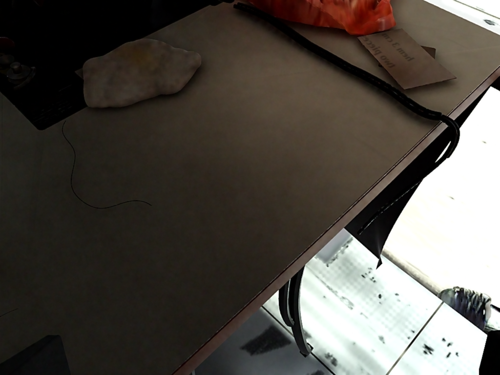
Measured from the fingertips in the gripper frame, the thin black cord at [298, 36] lies 0.024 meters to the right, 0.046 meters up and 0.247 meters forward.
My fingers reach the brown cardboard card at [424, 67] once I move 0.107 meters to the right, 0.029 meters up and 0.224 meters forward.
To line the gripper up with point [200, 20] in its own frame, it must move 0.055 meters up.
From the fingertips, the distance to point [137, 76] comes to 0.214 meters.
On the wrist cam picture, point [69, 132] is away from where the fingers aim, vertically, by 0.002 meters up.
The lateral move that lines the hand up with point [200, 20] is 0.046 meters to the left.
